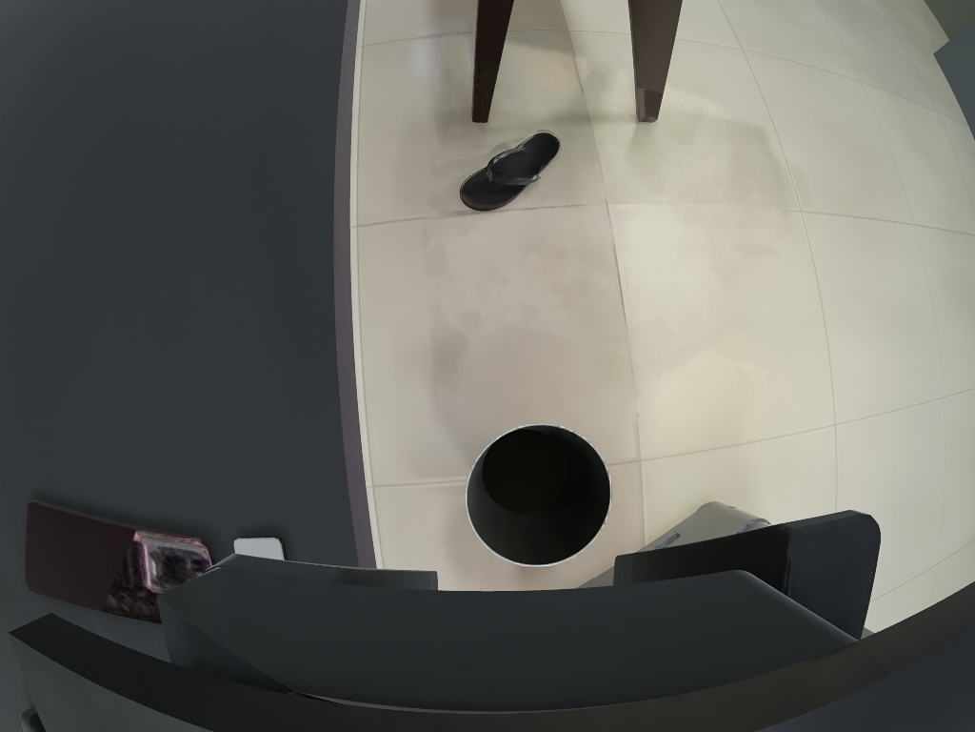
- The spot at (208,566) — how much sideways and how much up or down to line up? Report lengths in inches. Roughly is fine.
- Left: 5 inches, down: 1 inch
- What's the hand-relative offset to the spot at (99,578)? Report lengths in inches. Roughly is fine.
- Left: 9 inches, down: 2 inches, forward: 2 inches
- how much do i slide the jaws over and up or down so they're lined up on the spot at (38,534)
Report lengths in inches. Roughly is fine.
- Left: 11 inches, down: 1 inch
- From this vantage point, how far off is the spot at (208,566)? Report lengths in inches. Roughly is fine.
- 6 inches
